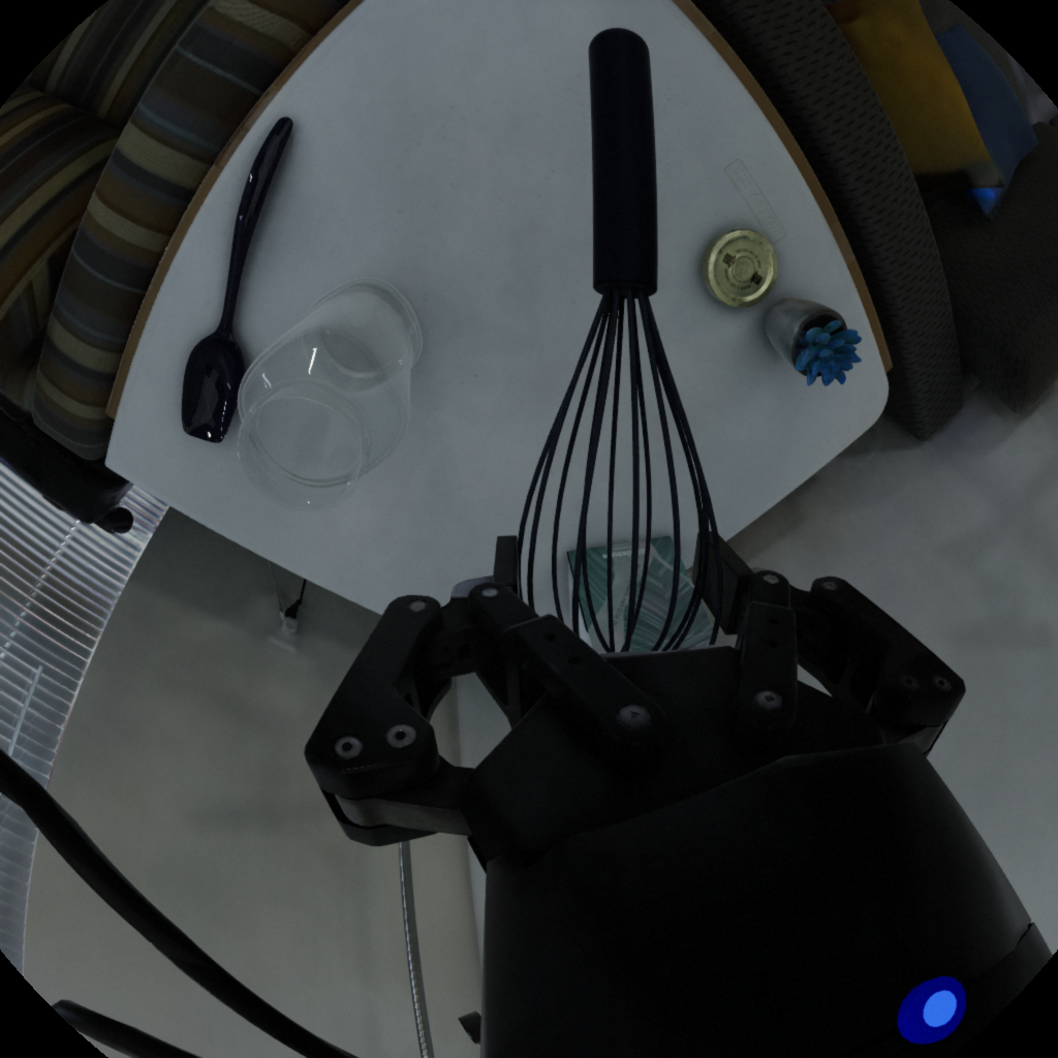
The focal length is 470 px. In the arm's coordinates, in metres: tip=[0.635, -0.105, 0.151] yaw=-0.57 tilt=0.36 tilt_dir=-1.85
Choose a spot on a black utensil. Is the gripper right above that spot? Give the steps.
Black utensil: at (218, 391)
Going straight down, the gripper lands at: (528, 344)
Gap right in the image ≈ -0.250 m
Gap up in the image ≈ 0.001 m
Image right, in the arm's axes = (cos(yaw), sin(yaw)) = (cos(-0.57), sin(-0.57)) = (0.842, -0.540)
Image up, in the arm's axes = (-sin(yaw), cos(yaw)) = (0.540, 0.842)
Move = gap right × image right + gap up × image up = -0.250 × (0.842, -0.540) + 0.001 × (0.540, 0.842) = (-0.210, 0.136) m
Goal = tip + move = (0.635, -0.105) + (-0.210, 0.136) = (0.425, 0.031) m
Length of the move = √((-0.210)² + 0.136²) = 0.250 m
Lined up (within 0.02 m)? 0.250 ≥ 0.02, so no
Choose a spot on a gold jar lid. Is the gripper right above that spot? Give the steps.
Gold jar lid: at (752, 262)
Going straight down, the gripper lands at: (528, 344)
Gap right in the image ≈ 0.173 m
Gap up in the image ≈ 0.075 m
Image right, in the arm's axes = (cos(yaw), sin(yaw)) = (cos(-0.57), sin(-0.57)) = (0.842, -0.540)
Image up, in the arm's axes = (-sin(yaw), cos(yaw)) = (0.540, 0.842)
Move = gap right × image right + gap up × image up = 0.173 × (0.842, -0.540) + 0.075 × (0.540, 0.842) = (0.186, -0.030) m
Goal = tip + move = (0.635, -0.105) + (0.186, -0.030) = (0.821, -0.135) m
Length of the move = √(0.186² + (-0.030)²) = 0.188 m
Lined up (within 0.02 m)? 0.188 ≥ 0.02, so no
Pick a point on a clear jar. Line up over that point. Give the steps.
Clear jar: at (314, 421)
Going straight down, the gripper lands at: (528, 344)
Gap right in the image ≈ -0.145 m
Gap up in the image ≈ -0.005 m
Image right, in the arm's axes = (cos(yaw), sin(yaw)) = (cos(-0.57), sin(-0.57)) = (0.842, -0.540)
Image up, in the arm's axes = (-sin(yaw), cos(yaw)) = (0.540, 0.842)
Move = gap right × image right + gap up × image up = -0.145 × (0.842, -0.540) + (-0.005) × (0.540, 0.842) = (-0.125, 0.074) m
Goal = tip + move = (0.635, -0.105) + (-0.125, 0.074) = (0.510, -0.031) m
Length of the move = √((-0.125)² + 0.074²) = 0.145 m
Lined up before moving (within 0.02 m)? 0.145 ≥ 0.02, so no
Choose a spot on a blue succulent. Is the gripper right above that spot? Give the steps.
Blue succulent: at (800, 339)
Going straight down, the gripper lands at: (528, 344)
Gap right in the image ≈ 0.203 m
Gap up in the image ≈ 0.028 m
Image right, in the arm's axes = (cos(yaw), sin(yaw)) = (cos(-0.57), sin(-0.57)) = (0.842, -0.540)
Image up, in the arm's axes = (-sin(yaw), cos(yaw)) = (0.540, 0.842)
Move = gap right × image right + gap up × image up = 0.203 × (0.842, -0.540) + 0.028 × (0.540, 0.842) = (0.186, -0.086) m
Goal = tip + move = (0.635, -0.105) + (0.186, -0.086) = (0.821, -0.191) m
Length of the move = √(0.186² + (-0.086)²) = 0.205 m
Lined up (within 0.02 m)? 0.205 ≥ 0.02, so no
